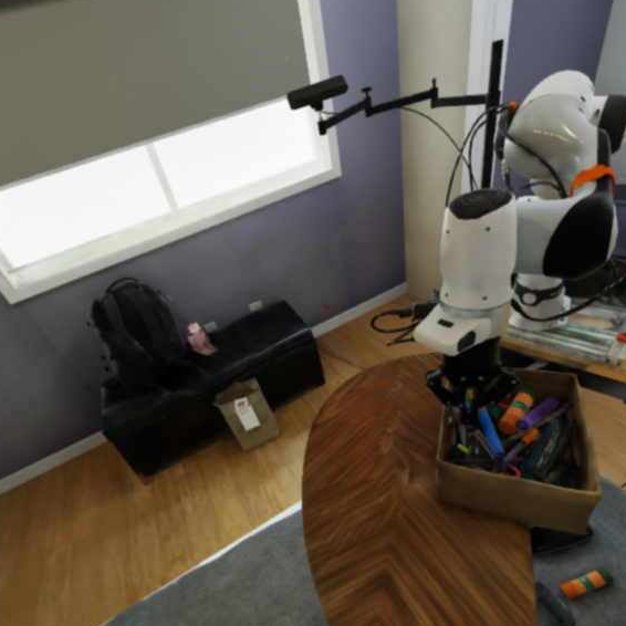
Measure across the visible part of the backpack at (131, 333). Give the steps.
Real size ≈ 38.6 cm
Edges: (105, 349), (171, 311)
Apparent size = √((171 - 105)² + (349 - 311)²) = 76 px
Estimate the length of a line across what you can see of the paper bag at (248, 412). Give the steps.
Real size ≈ 22.3 cm
Edges: (228, 423), (266, 403)
Apparent size = √((266 - 228)² + (423 - 403)²) = 43 px
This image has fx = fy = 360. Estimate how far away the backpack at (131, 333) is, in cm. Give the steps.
Depth = focal length × real size / apparent size = 360 × 38.6 / 76 = 182.8 cm
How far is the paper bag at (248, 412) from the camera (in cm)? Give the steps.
Depth = focal length × real size / apparent size = 360 × 22.3 / 43 = 186.7 cm
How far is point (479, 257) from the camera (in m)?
0.432
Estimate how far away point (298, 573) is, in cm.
103.1
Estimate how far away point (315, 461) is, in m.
0.740
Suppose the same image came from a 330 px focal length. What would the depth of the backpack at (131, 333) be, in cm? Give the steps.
Depth = focal length × real size / apparent size = 330 × 38.6 / 76 = 167.6 cm
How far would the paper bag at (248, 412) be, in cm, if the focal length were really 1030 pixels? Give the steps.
Depth = focal length × real size / apparent size = 1030 × 22.3 / 43 = 534.2 cm
